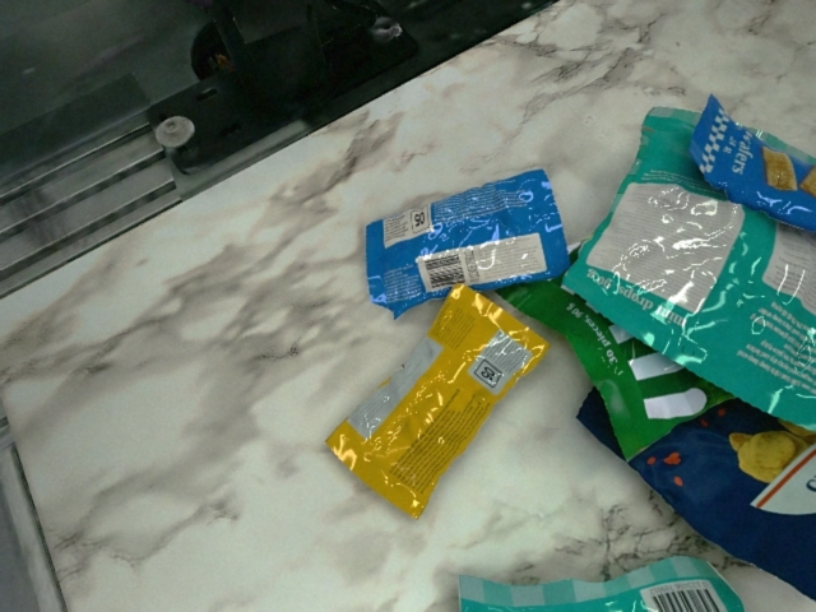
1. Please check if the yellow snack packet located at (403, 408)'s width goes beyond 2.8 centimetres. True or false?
True
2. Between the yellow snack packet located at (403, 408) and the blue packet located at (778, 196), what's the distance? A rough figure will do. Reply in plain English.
21 centimetres
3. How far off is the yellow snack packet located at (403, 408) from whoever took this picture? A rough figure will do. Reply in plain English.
Somewhere near 25 centimetres.
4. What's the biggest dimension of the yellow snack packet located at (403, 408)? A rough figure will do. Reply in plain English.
My estimate is 12 centimetres.
